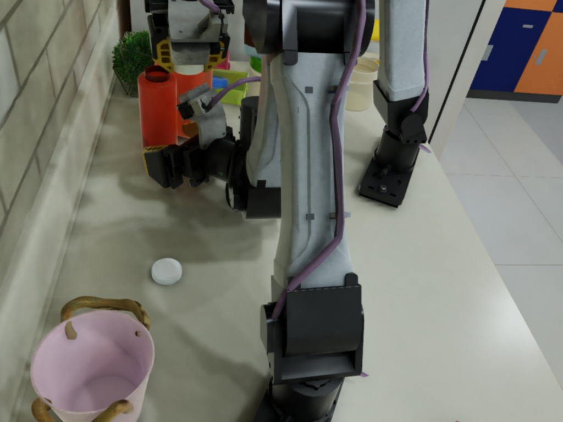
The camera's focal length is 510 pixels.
Verify: the pink bucket at (x=100, y=365) has smaller depth from the camera than point (x=471, y=57).
yes
Verify: point (x=208, y=323) has smaller depth from the camera than the green plant ball at (x=132, y=55).
yes
Verify: point (x=462, y=310) has smaller depth from the camera than point (x=467, y=77).
yes
Verify: point (x=380, y=293) has smaller depth from the camera than point (x=29, y=277).
no
Based on this photo, what's the distance between point (x=471, y=57) and the green plant ball at (x=132, y=55) in cm? Leave out the unit.
80.5
